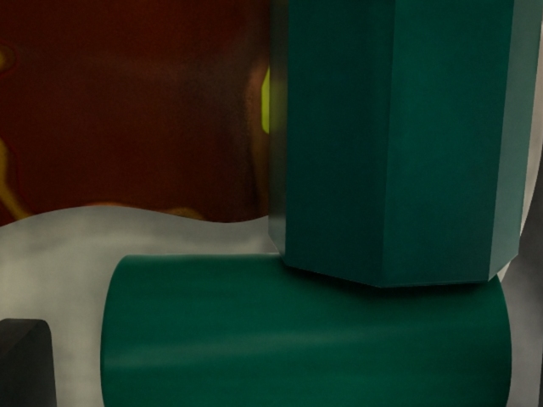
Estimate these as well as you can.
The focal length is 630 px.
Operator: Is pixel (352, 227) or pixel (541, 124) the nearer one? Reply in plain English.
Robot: Comparing how far pixel (352, 227) and pixel (541, 124) are from the camera, the nearer is pixel (352, 227).
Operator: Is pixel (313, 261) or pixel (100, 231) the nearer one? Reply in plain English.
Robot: Comparing how far pixel (313, 261) and pixel (100, 231) are from the camera, the nearer is pixel (313, 261).
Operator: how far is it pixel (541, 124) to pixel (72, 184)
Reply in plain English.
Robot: distance from pixel (541, 124) to pixel (72, 184) is roughly 8.3 cm
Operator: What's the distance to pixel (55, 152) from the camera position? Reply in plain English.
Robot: The camera is separated from pixel (55, 152) by 9.8 cm.
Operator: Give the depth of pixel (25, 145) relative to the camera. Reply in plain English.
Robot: From where the picture was taken, pixel (25, 145) is about 9.7 cm away.
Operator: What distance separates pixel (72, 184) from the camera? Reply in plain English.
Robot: From the viewpoint of this photo, pixel (72, 184) is 10.0 cm away.
